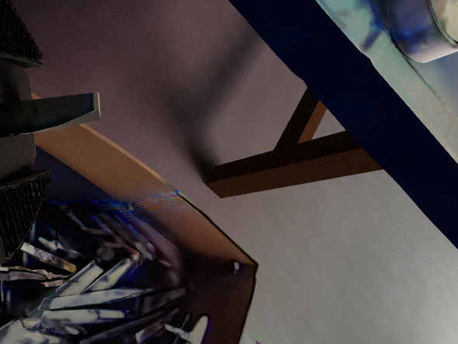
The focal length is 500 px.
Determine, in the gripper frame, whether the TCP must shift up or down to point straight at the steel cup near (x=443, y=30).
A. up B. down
A
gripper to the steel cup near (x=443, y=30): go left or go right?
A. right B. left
A
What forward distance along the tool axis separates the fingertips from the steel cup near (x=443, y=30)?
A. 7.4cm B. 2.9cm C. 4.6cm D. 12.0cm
D
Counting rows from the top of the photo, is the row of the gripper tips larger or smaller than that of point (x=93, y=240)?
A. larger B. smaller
B
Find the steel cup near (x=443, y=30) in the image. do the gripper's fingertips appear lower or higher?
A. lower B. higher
A
